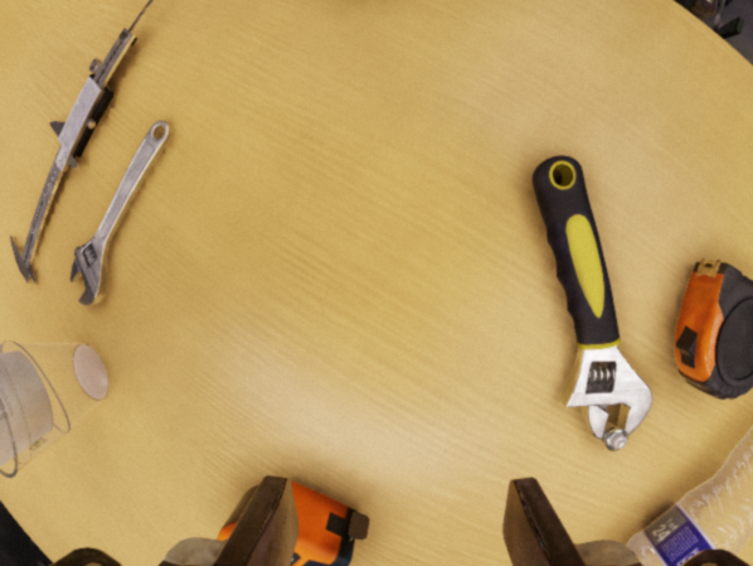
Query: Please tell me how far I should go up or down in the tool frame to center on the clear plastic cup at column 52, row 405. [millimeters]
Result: 37 down
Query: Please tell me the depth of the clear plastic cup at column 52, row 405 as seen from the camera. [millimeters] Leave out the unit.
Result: 154
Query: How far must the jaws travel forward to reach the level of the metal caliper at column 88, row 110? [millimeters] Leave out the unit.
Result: 126
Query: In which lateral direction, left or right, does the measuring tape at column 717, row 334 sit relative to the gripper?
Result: right
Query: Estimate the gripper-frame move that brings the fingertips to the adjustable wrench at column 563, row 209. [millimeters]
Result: 79 right, 83 up, 92 forward
